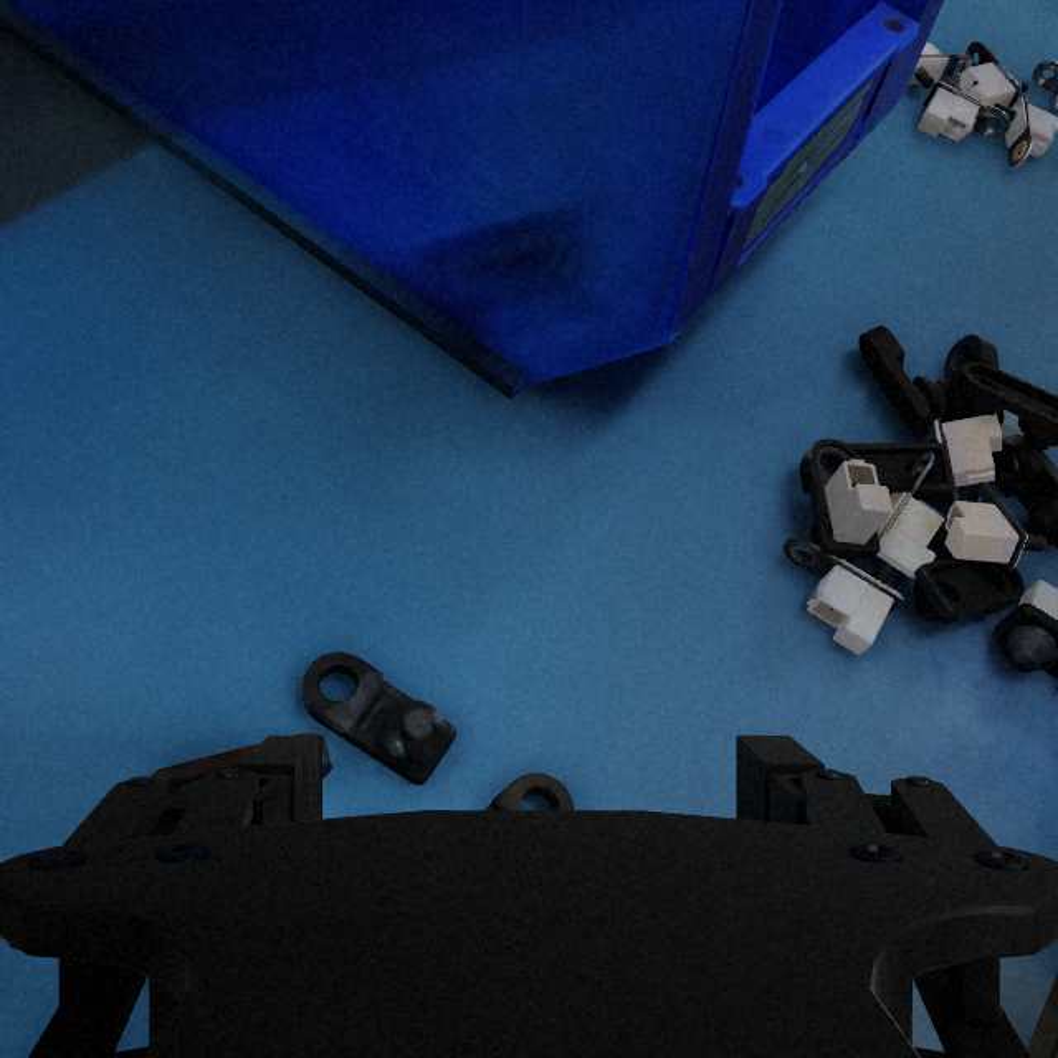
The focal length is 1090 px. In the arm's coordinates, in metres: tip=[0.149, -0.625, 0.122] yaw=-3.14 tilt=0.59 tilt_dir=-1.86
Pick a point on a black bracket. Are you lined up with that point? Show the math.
Black bracket: pixel (967, 387)
Where the gripper would land: (423, 969)
Offset right in the picture ≈ 0.187 m
Offset up in the picture ≈ 0.205 m
Picture right, in the arm's axes = (cos(yaw), sin(yaw)) = (cos(-3.14), sin(-3.14)) = (-1.000, -0.002)
Picture up, in the arm's axes = (-sin(yaw), cos(yaw)) = (0.002, -1.000)
Move = offset right * picture right + offset up * picture up = 0.187 * (-1.000, -0.002) + 0.205 * (0.002, -1.000) = (-0.187, -0.205) m
Goal = tip + move = (0.149, -0.625) + (-0.187, -0.205) = (-0.038, -0.830) m
Length of the move = sqrt((-0.187)^2 + (-0.205)^2) = 0.277 m
Lined up (within 0.02 m)? 0.277 >= 0.02, so no
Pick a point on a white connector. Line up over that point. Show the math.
White connector: pixel (850, 516)
Where the gripper would land: (423, 969)
Offset right in the picture ≈ 0.130 m
Offset up in the picture ≈ 0.141 m
Picture right, in the arm's axes = (cos(yaw), sin(yaw)) = (cos(-3.14), sin(-3.14)) = (-1.000, -0.002)
Picture up, in the arm's axes = (-sin(yaw), cos(yaw)) = (0.002, -1.000)
Move = offset right * picture right + offset up * picture up = 0.130 * (-1.000, -0.002) + 0.141 * (0.002, -1.000) = (-0.130, -0.141) m
Goal = tip + move = (0.149, -0.625) + (-0.130, -0.141) = (0.019, -0.766) m
Length of the move = sqrt((-0.130)^2 + (-0.141)^2) = 0.192 m
Lined up to begin with (within 0.02 m)? 0.192 >= 0.02, so no
